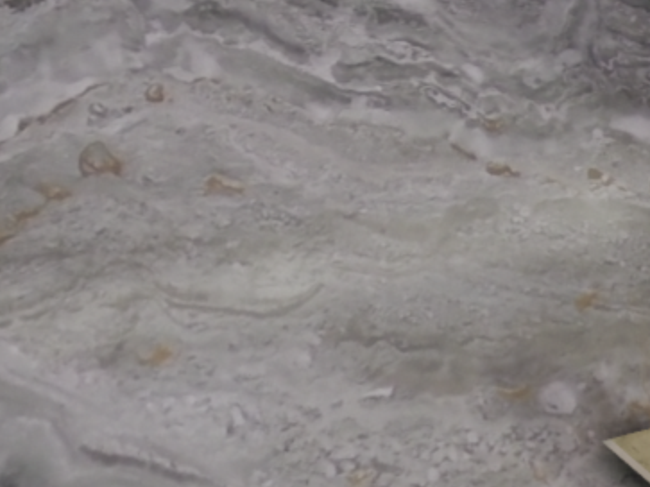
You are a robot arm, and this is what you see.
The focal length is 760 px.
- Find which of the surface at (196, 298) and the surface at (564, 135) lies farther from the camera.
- The surface at (564, 135)
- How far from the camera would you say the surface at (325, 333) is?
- 0.233 m
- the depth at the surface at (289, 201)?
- 0.256 m
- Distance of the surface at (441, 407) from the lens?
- 0.223 m
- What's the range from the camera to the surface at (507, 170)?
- 0.267 m
